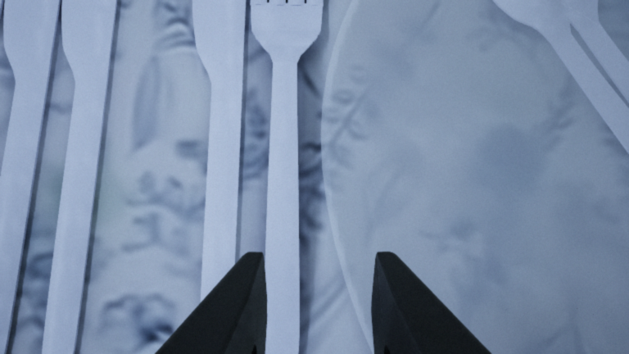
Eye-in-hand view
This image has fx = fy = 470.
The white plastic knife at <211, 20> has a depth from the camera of 6.5 inches.
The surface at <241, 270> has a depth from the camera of 2.7 inches.
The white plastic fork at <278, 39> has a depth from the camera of 6.3 inches.
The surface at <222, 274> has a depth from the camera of 5.7 inches.
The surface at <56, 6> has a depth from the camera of 6.5 inches.
